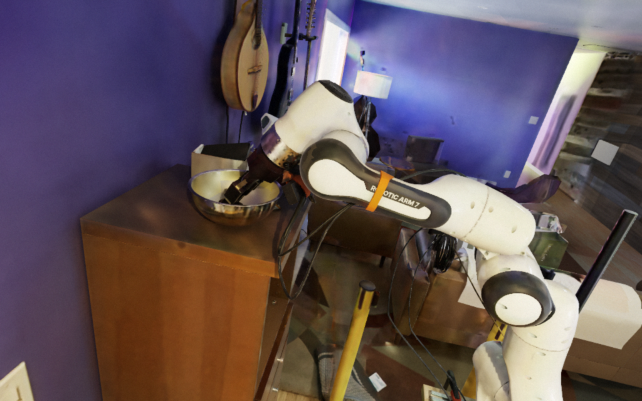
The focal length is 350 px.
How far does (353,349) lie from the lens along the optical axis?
1.506 m

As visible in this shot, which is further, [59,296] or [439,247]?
[439,247]

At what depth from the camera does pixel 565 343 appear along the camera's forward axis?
2.151 feet

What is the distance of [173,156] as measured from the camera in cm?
102.8

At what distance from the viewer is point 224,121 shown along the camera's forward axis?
134.3 cm

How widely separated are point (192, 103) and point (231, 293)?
643 millimetres

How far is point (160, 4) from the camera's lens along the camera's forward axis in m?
0.818

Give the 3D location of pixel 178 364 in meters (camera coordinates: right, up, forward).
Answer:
(-0.324, -0.374, 0.802)

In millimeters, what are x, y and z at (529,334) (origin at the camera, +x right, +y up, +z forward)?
(397, -255, 673)

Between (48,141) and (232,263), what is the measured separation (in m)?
0.375

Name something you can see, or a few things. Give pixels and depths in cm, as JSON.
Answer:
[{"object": "yellow post", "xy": [367, 287], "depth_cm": 138.3}, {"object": "mandolin", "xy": [245, 55], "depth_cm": 115.7}, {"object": "electric guitar", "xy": [285, 82], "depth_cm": 155.5}]

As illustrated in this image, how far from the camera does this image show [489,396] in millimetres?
812

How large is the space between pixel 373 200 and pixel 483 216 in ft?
0.635

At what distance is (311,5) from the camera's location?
1.745m

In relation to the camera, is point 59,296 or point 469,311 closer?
point 59,296

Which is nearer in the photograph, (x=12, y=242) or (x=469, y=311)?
(x=12, y=242)

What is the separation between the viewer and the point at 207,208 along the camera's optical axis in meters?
0.688

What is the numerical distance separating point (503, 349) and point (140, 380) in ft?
2.732
